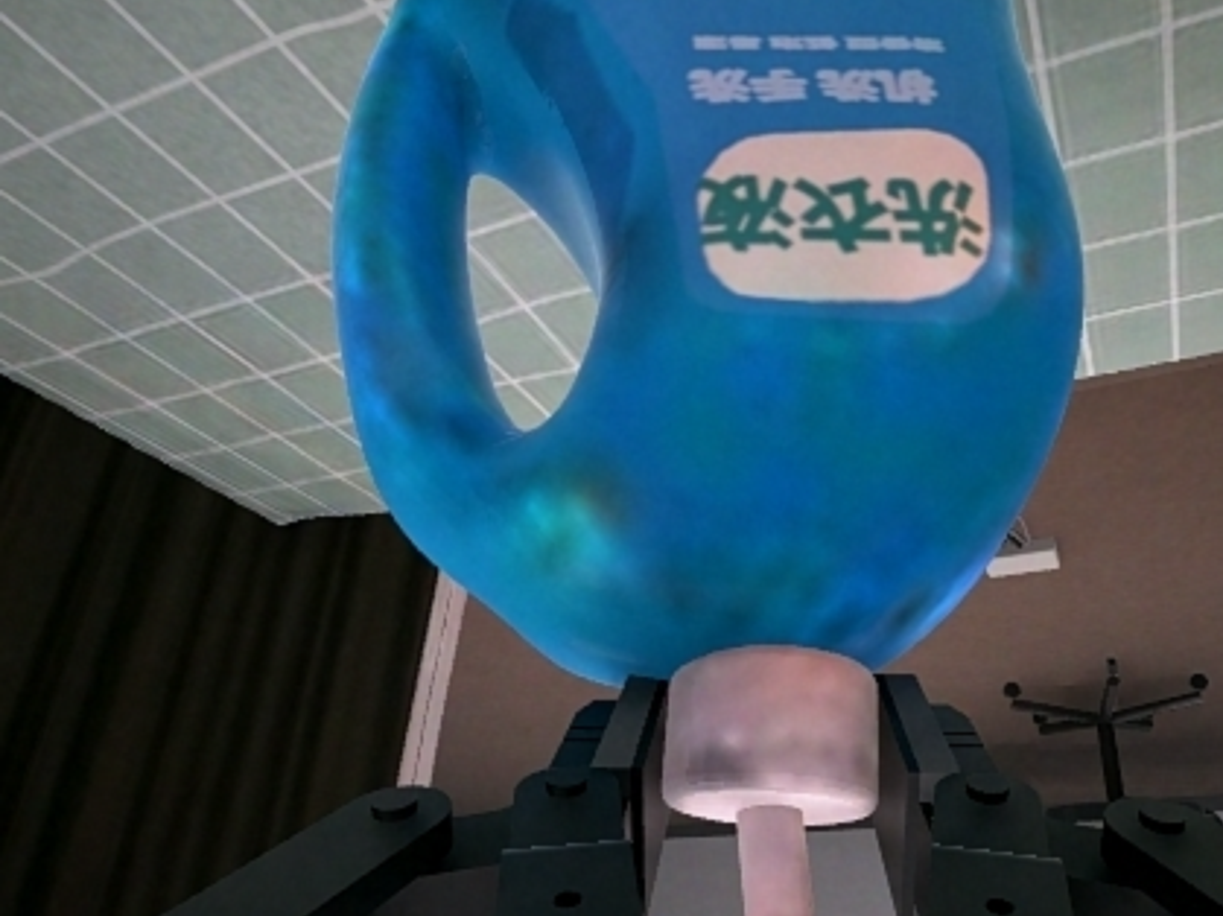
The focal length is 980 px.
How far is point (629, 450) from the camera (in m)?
0.136
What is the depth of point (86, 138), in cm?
35.7
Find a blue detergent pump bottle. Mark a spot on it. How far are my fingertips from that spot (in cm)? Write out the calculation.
Where the fingertips would meet: at (771, 744), depth ≈ 15.4 cm
Blue detergent pump bottle: at (897, 252), depth ≈ 14.4 cm
Ahead = object depth - fingertip depth = 14.4 - 15.4 = -1.0 cm
Right of the fingertips ≈ 1.8 cm
Down from the fingertips ≈ -7.4 cm
Straight-line distance = √(ahead² + right² + down²) = √((-1.0)² + 1.8² + (-7.4)²) = 7.7 cm
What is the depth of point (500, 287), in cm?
42.7
